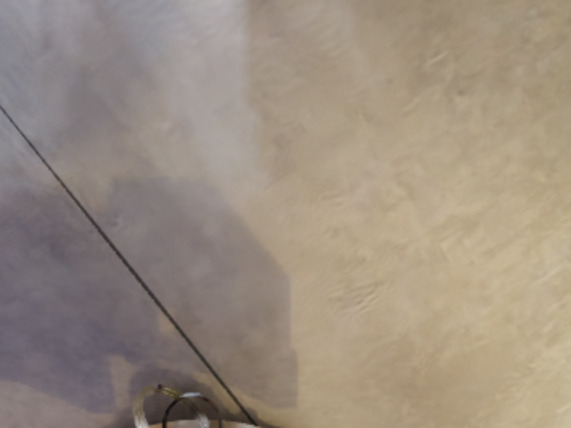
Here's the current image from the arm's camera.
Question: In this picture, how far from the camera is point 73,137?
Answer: About 3.4 inches.

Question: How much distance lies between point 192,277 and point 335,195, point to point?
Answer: About 1.7 inches.

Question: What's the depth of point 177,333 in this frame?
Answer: About 4.1 inches.

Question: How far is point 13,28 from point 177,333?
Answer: About 3.1 inches.

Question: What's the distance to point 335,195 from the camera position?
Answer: About 3.8 inches.

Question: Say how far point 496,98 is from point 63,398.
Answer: About 5.5 inches.

